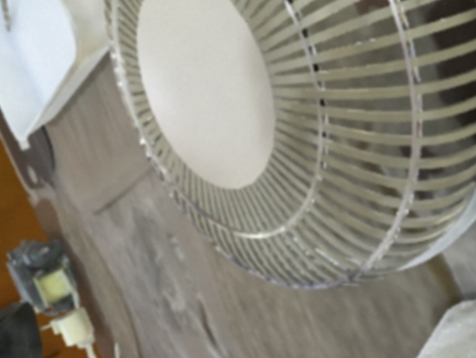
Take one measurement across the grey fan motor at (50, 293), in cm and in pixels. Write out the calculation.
Physical span ~ 12.6 cm
Edge pixels: (29, 239), (71, 346)
Span in the image = sqrt((71 - 29)**2 + (346 - 239)**2) = 115 px
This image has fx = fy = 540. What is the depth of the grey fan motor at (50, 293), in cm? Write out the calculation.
Depth = focal length * physical span / span in the image = 540 * 12.6 / 115 = 59.2 cm
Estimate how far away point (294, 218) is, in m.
0.196
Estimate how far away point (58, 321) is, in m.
0.557
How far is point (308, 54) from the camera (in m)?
0.166
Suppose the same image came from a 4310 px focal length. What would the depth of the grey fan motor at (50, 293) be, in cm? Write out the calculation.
Depth = focal length * physical span / span in the image = 4310 * 12.6 / 115 = 472.2 cm
